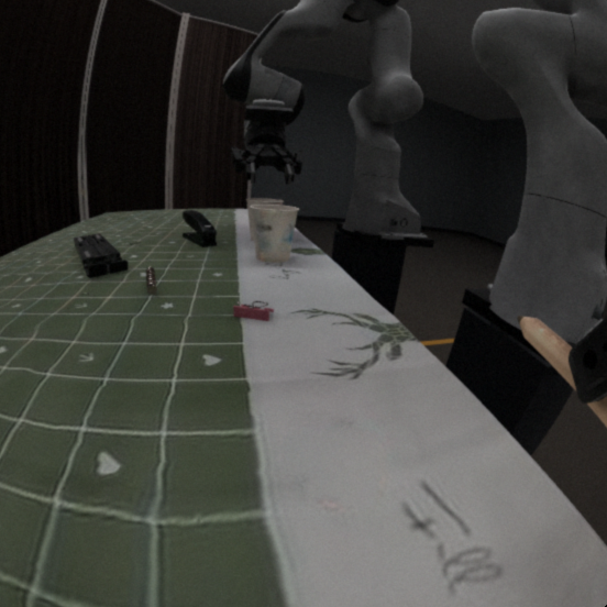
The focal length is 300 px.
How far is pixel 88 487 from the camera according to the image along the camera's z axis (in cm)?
9.6

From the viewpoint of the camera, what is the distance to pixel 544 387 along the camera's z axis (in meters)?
0.23

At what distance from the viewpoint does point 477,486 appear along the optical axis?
0.12 m

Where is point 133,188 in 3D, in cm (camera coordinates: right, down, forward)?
(-80.5, -53.9, 118.8)

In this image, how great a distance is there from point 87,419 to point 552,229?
0.41m

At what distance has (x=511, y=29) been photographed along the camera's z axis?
16.5cm

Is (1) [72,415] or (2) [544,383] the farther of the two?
(2) [544,383]

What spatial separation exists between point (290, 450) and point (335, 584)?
73mm

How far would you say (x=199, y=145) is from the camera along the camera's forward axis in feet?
4.65

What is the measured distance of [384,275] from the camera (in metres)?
0.71

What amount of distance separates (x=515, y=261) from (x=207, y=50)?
179.7 cm

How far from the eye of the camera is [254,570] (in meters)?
0.08

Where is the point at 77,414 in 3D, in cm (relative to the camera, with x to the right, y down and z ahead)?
(-13.3, 6.6, 13.3)

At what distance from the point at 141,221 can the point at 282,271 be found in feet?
1.98

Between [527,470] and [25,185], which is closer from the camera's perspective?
[527,470]

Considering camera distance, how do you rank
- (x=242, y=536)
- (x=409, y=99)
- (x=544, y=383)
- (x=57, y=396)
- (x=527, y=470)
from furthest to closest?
(x=409, y=99) → (x=544, y=383) → (x=57, y=396) → (x=527, y=470) → (x=242, y=536)

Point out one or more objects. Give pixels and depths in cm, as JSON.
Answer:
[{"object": "black stapler", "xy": [203, 229], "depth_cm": 49.0}, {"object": "pink binder clip", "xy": [265, 311], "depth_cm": 26.3}, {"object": "white paper cup", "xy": [273, 239], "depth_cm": 41.9}, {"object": "black folding stand", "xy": [97, 251], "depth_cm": 39.0}]

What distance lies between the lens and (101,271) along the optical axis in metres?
0.33
